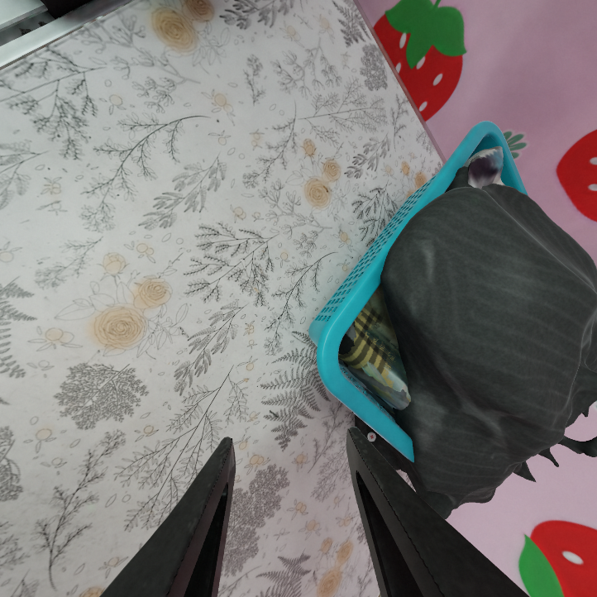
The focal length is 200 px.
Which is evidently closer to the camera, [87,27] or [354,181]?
[87,27]

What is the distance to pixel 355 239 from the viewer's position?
0.945ft

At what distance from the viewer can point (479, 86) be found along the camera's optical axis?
1.086 feet

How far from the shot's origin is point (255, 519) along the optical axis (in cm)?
22.4

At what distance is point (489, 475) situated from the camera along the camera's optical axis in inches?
6.93

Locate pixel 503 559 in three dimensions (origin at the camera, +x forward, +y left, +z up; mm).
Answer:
(286, -287, -369)

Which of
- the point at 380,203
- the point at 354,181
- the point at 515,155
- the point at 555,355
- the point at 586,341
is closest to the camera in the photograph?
the point at 555,355

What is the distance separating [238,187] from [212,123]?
0.215 feet

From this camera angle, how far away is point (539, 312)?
131 mm

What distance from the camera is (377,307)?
8.58 inches

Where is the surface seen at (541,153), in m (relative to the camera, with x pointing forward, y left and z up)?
(0.348, -0.392, 0.234)

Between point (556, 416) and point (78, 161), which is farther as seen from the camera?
point (78, 161)

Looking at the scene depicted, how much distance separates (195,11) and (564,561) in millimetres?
763

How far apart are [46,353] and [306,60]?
413mm

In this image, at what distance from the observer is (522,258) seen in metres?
0.139

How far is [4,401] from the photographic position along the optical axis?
14.4 centimetres

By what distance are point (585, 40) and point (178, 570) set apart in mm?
561
